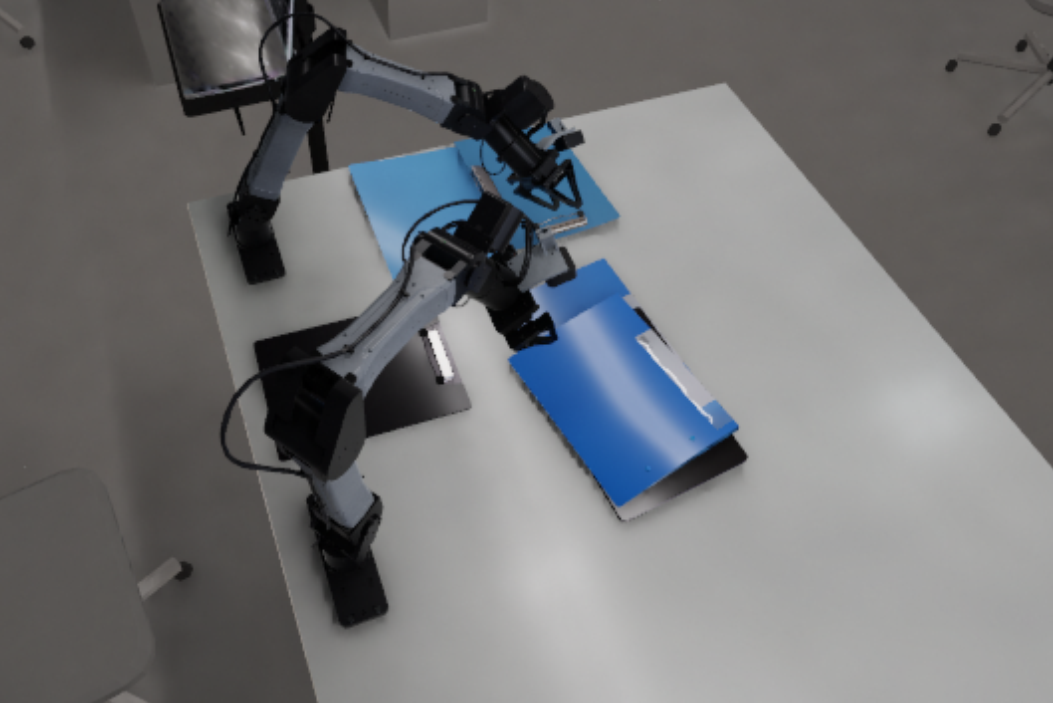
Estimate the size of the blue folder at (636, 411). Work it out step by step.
True size ~ 30.3 cm
Edge pixels: (568, 320), (678, 467)
Size in the image = sqrt((678 - 568)**2 + (467 - 320)**2) = 184 px
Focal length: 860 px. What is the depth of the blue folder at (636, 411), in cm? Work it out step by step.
Depth = focal length * true size / size in the image = 860 * 30.3 / 184 = 141.6 cm
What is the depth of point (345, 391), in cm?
86.0
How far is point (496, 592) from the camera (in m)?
1.214
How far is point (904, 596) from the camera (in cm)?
122.9
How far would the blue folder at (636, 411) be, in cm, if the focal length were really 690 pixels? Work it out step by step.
Depth = focal length * true size / size in the image = 690 * 30.3 / 184 = 113.6 cm
